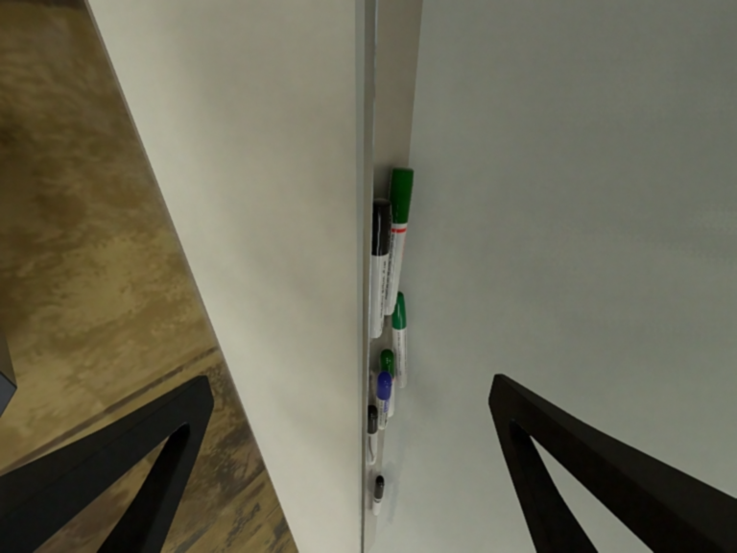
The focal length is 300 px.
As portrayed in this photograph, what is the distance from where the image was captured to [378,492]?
0.559 m

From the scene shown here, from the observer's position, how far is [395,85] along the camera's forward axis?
8.05 inches

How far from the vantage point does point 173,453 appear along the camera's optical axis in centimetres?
8.8

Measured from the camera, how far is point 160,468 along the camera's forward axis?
86 millimetres

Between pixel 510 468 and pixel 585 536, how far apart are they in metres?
0.022

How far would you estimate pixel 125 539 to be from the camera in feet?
0.246

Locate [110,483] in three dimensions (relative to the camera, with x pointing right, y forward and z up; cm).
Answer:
(-5.5, 6.4, -4.5)

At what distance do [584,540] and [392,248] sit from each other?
207mm

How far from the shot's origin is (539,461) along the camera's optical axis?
0.292ft

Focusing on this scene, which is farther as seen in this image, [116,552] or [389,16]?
[389,16]

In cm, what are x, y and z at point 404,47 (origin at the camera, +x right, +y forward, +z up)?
(2.4, 19.7, 15.1)

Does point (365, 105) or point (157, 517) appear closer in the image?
point (157, 517)

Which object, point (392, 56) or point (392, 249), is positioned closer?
point (392, 56)

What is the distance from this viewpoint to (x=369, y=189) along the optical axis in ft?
0.692

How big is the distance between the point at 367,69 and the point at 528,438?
0.199 metres

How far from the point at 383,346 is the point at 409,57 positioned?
0.278m

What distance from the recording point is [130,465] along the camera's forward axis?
69mm
